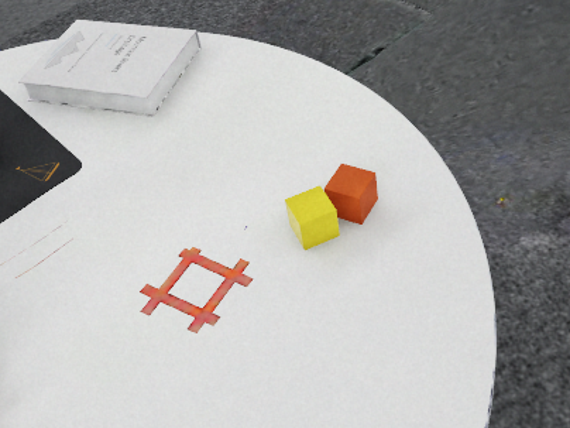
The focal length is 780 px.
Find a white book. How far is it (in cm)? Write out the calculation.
Location: (129, 85)
Edges: (36, 61), (183, 74)
Size in pixels = √((183 − 36)² + (74 − 61)²) = 148 px
True size ≈ 24.5 cm
Distance = focal length × true size ÷ size in pixels = 780 × 24.5 ÷ 148 = 129.1 cm
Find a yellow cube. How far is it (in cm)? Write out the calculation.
Location: (319, 226)
Edges: (302, 192), (322, 242)
Size in pixels = √((322 − 302)² + (242 − 192)²) = 54 px
True size ≈ 6.8 cm
Distance = focal length × true size ÷ size in pixels = 780 × 6.8 ÷ 54 = 98.2 cm
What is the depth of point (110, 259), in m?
1.00
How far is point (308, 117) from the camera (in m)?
1.16
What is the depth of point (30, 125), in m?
1.22
